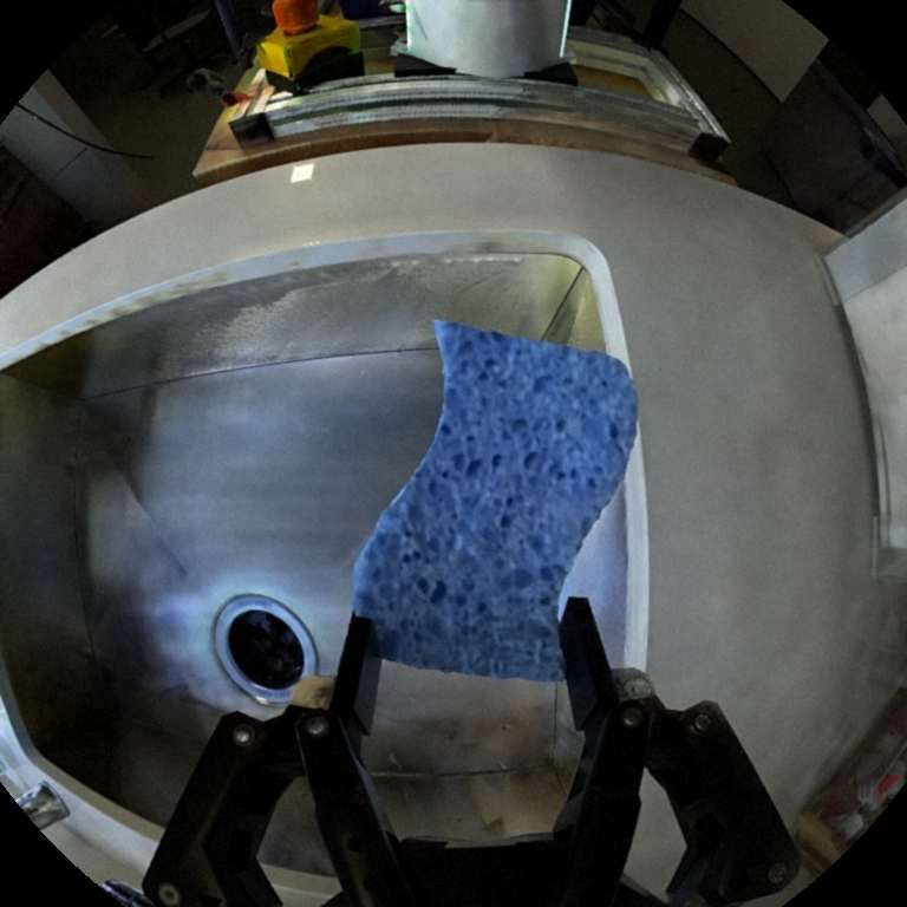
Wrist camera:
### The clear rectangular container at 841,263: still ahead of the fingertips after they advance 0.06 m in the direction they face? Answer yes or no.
yes

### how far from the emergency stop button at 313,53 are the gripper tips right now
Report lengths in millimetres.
431

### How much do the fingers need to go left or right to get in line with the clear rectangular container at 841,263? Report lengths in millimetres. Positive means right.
292

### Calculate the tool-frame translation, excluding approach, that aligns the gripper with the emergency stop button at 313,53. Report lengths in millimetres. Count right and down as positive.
[-130, -322]

